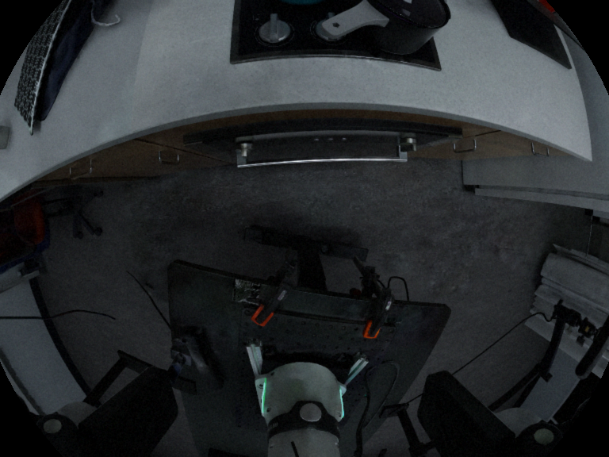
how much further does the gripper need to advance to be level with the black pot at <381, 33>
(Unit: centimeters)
11.2
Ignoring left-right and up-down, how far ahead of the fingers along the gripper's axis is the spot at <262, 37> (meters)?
0.140
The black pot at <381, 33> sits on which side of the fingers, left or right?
right
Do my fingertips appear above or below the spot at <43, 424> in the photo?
above
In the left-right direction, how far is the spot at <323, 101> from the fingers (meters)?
0.027 right
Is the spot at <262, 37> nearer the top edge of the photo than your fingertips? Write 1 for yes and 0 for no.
1
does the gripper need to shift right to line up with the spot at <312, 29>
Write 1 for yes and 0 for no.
1
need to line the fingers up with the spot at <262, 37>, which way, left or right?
left
